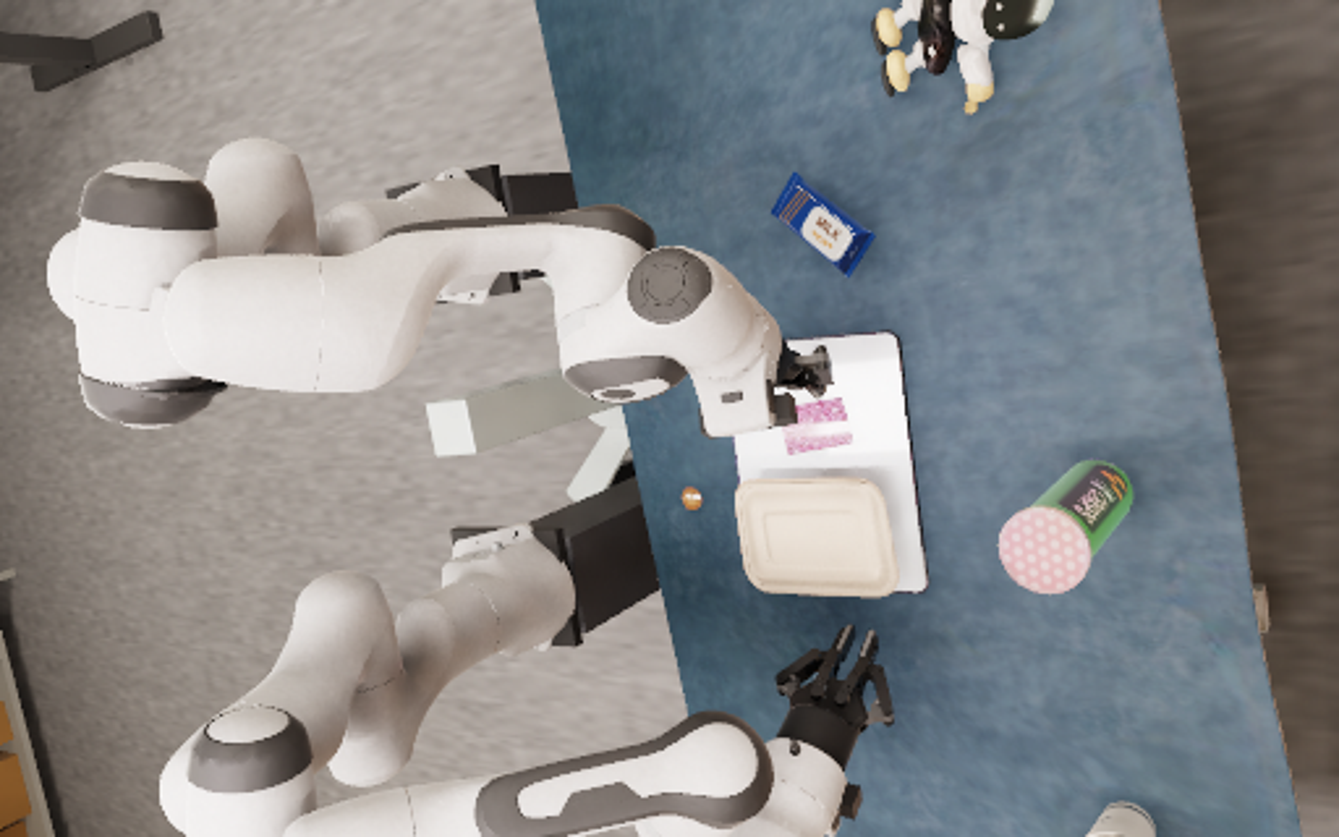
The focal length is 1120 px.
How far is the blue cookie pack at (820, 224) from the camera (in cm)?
130.5
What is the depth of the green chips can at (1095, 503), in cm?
104.2
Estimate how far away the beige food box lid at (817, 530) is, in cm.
134.0
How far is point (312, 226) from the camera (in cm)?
124.2
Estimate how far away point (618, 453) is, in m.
2.137
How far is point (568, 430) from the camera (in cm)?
245.3
